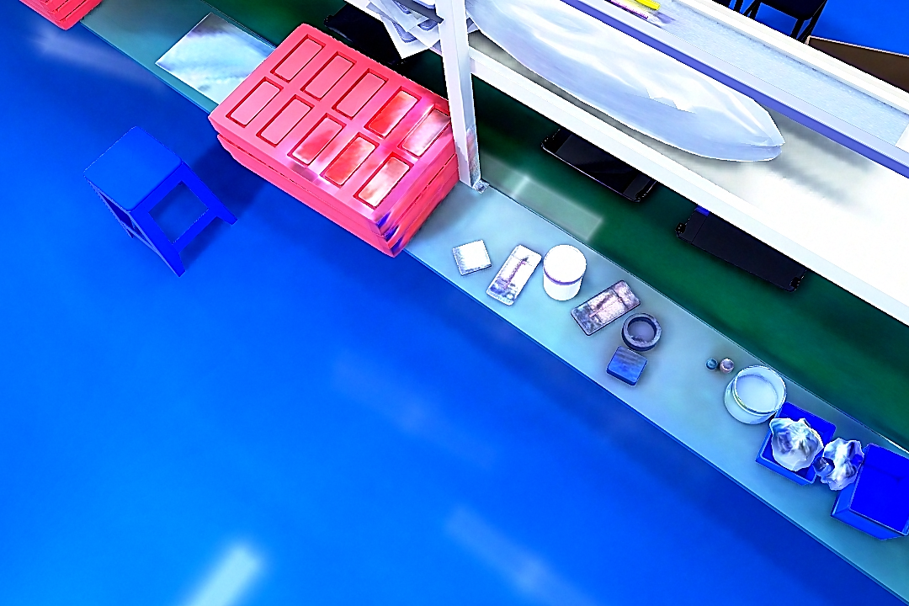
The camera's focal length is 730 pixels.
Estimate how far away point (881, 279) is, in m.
1.39
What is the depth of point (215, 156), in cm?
325.9
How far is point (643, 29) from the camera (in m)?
1.24
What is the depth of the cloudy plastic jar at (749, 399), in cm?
174.3
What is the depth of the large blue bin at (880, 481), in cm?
166.0
